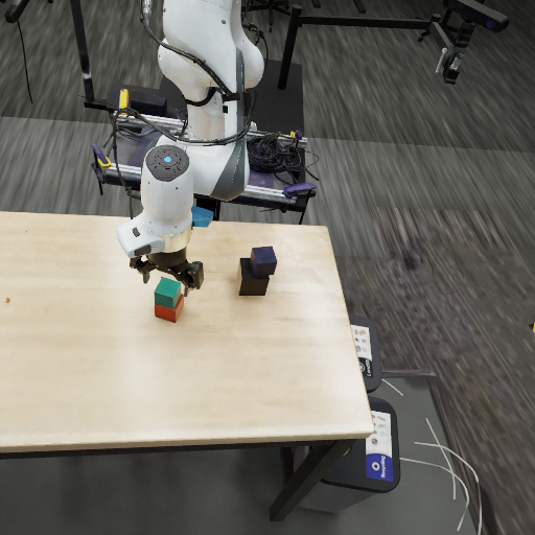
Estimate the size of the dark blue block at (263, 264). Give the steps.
True span ~ 6.9 cm
Edge pixels: (261, 246), (265, 275)
Span in pixels = sqrt((265 - 261)**2 + (275 - 246)**2) = 29 px
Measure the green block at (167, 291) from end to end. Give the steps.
True span ~ 6.1 cm
Edge pixels: (163, 306), (171, 280)
Span in pixels = sqrt((171 - 163)**2 + (306 - 280)**2) = 27 px
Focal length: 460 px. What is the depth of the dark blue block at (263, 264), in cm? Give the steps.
Depth = focal length * true span / span in pixels = 460 * 6.9 / 29 = 109.4 cm
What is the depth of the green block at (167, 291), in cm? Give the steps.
Depth = focal length * true span / span in pixels = 460 * 6.1 / 27 = 103.9 cm
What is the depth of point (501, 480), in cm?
194.8
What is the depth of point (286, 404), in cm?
96.0
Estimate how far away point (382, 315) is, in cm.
240.3
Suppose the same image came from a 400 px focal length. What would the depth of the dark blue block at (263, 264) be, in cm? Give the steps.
Depth = focal length * true span / span in pixels = 400 * 6.9 / 29 = 95.2 cm
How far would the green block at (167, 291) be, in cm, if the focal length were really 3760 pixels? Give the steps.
Depth = focal length * true span / span in pixels = 3760 * 6.1 / 27 = 849.5 cm
